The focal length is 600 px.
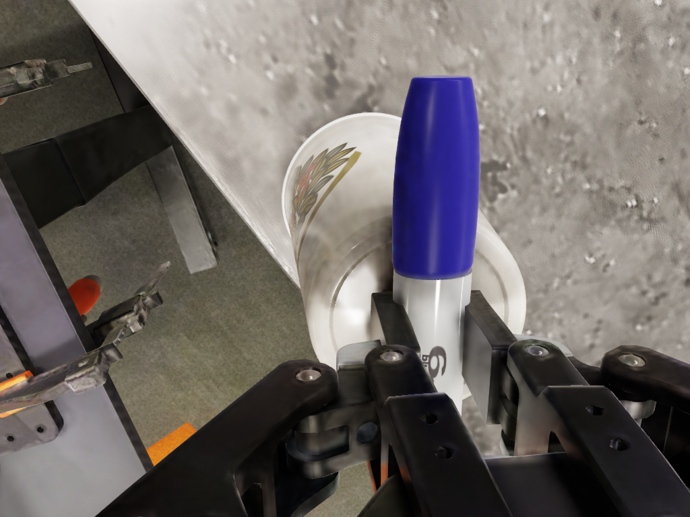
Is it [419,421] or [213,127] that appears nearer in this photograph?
[419,421]

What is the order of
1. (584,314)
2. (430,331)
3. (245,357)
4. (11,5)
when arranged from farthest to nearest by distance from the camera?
(245,357) → (11,5) → (584,314) → (430,331)

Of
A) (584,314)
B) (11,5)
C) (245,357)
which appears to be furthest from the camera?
(245,357)

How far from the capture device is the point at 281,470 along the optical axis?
12.8 centimetres

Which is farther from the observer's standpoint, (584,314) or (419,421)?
(584,314)

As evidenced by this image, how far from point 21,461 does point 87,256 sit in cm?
90.0

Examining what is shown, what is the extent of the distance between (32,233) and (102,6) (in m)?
0.218

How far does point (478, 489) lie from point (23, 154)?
2.125ft

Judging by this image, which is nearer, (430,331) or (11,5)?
(430,331)

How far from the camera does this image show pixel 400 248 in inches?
6.06

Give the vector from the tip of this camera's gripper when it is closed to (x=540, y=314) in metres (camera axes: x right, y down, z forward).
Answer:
(0.089, 0.014, 0.169)

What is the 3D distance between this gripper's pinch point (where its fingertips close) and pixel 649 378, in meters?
0.068

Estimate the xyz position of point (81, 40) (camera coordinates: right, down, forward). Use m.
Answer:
(-0.517, -0.427, 1.177)

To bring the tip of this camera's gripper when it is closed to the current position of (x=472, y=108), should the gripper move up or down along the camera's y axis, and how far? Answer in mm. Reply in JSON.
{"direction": "up", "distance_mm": 55}

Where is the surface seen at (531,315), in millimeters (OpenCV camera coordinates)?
(107, 33, 345)

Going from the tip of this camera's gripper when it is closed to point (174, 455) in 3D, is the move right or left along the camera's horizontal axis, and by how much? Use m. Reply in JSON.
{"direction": "left", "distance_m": 0.051}

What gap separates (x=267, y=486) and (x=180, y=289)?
1.306 metres

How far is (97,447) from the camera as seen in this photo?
491 millimetres

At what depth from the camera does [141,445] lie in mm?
507

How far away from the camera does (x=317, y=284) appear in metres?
0.172

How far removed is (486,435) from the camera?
37.0 cm

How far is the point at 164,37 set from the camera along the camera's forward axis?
28.4 cm

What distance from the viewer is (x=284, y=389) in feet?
0.382

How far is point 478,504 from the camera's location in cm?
8.0

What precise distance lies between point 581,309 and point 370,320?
212mm

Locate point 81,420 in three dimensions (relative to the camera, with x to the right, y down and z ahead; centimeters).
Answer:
(-21.1, 13.0, 48.2)

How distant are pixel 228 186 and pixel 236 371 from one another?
46.74 inches
